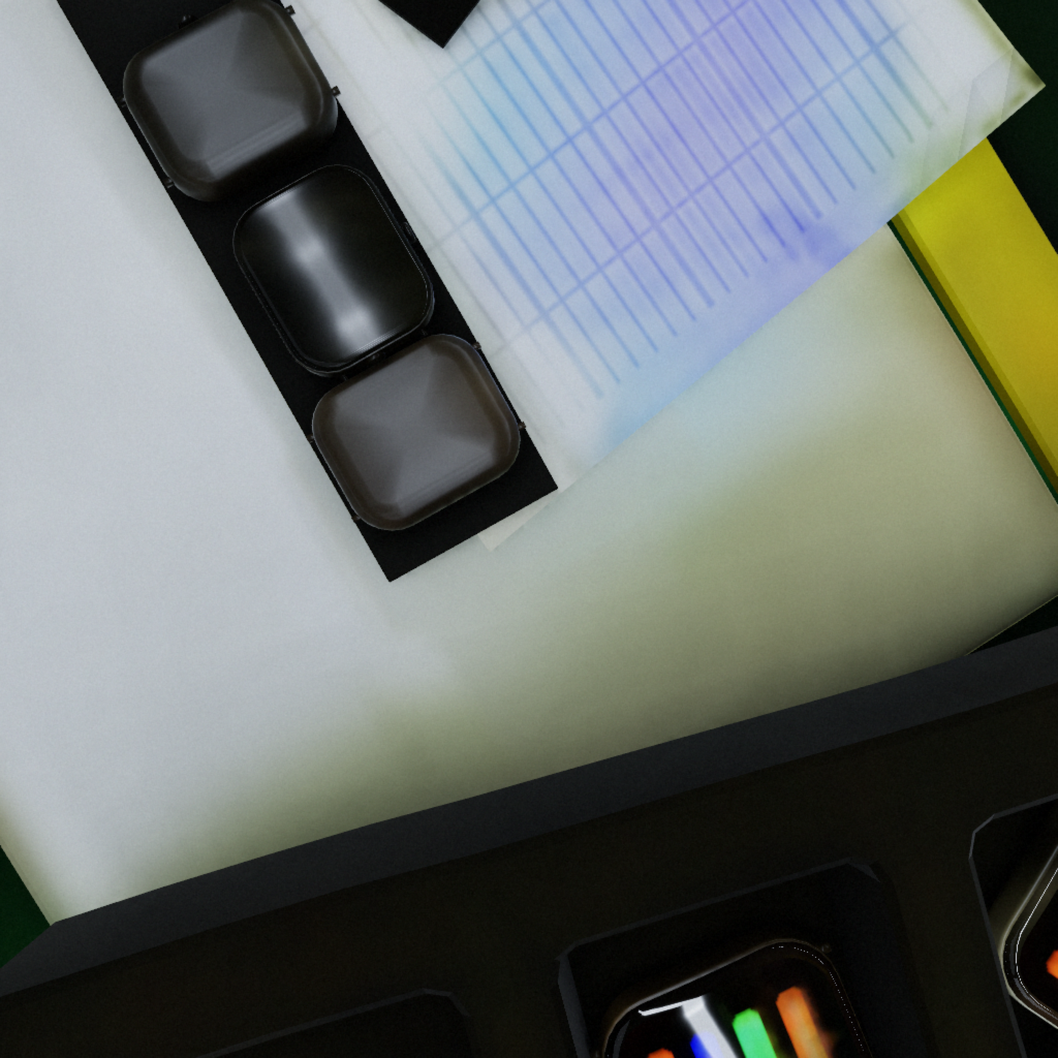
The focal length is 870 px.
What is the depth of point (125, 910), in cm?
16.9
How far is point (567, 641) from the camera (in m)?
0.239
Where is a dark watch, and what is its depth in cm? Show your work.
Pixel: (373, 298)
Endpoints: (266, 312), (411, 230)
Apparent size = sqrt((411 - 266)^2 + (312 - 230)^2) = 167 px
Real size: about 4.3 cm
Depth = focal length * real size / apparent size = 870 * 4.3 / 167 = 22.4 cm
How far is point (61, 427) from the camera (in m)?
0.231
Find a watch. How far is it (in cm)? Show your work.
Pixel: (392, 458)
Endpoints: (333, 474), (495, 382)
Apparent size = sqrt((495 - 333)^2 + (474 - 382)^2) = 186 px
Real size: about 4.8 cm
Depth = focal length * real size / apparent size = 870 * 4.8 / 186 = 22.5 cm
